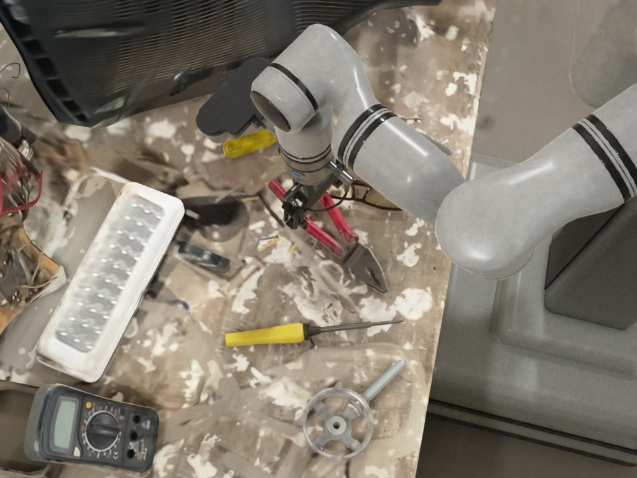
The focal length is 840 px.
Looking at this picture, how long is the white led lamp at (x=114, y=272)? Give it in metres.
0.251

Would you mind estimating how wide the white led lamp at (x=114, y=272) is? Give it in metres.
0.085

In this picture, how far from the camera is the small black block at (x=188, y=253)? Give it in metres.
1.053

